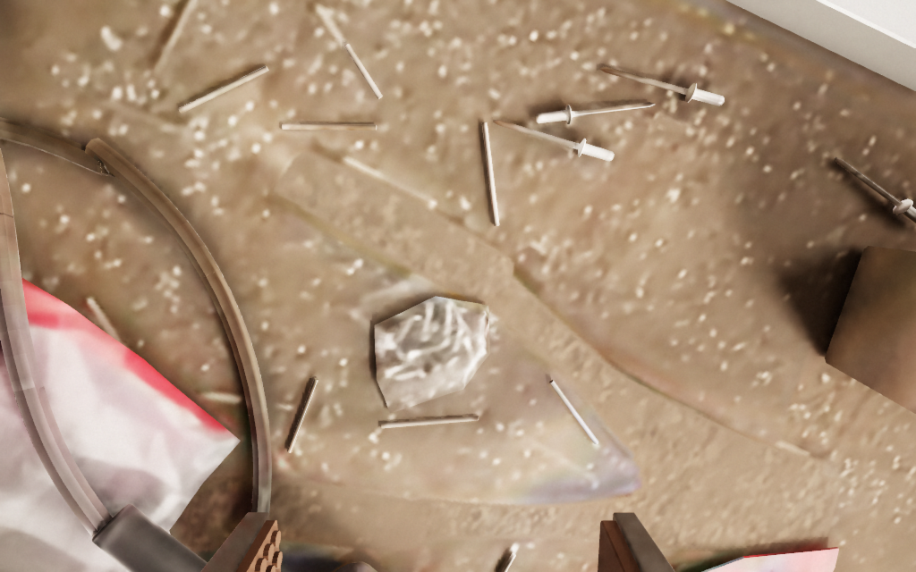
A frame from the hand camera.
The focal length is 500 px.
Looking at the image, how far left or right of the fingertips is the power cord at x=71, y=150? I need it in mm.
left: 123 millimetres
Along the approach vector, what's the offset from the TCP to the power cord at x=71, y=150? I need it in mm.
67 millimetres
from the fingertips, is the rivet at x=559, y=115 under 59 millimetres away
no
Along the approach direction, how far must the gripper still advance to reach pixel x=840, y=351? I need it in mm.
69 millimetres
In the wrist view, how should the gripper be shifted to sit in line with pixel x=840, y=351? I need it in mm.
right: 139 millimetres; up: 21 millimetres
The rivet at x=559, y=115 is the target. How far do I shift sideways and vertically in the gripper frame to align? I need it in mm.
right: 37 millimetres; up: 102 millimetres
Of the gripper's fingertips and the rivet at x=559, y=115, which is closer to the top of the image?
the rivet at x=559, y=115
